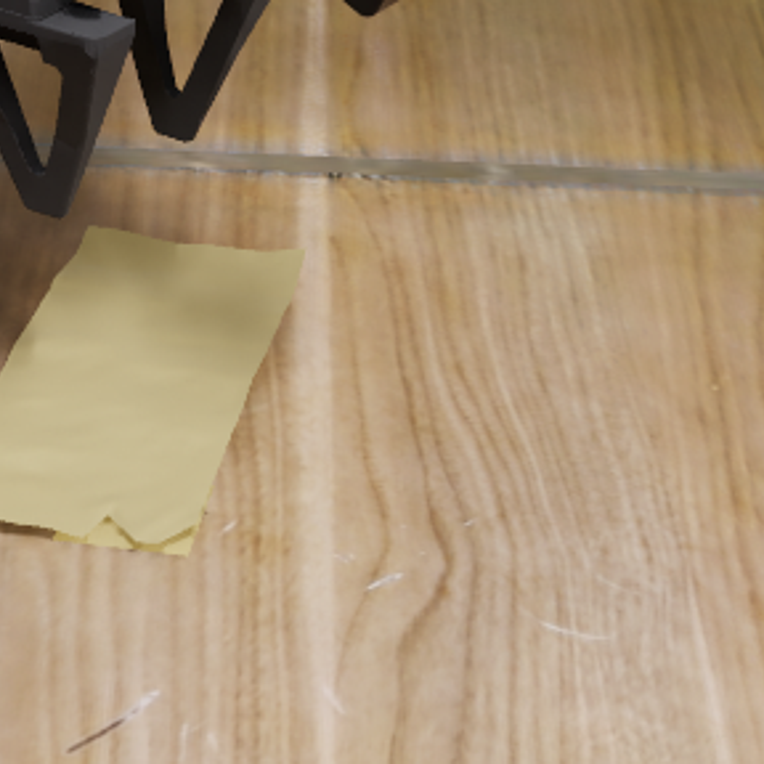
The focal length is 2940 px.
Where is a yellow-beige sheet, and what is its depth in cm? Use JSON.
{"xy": [163, 393], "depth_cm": 94.8}
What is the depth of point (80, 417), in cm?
93.2
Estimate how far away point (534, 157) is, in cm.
114.0
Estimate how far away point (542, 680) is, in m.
0.821
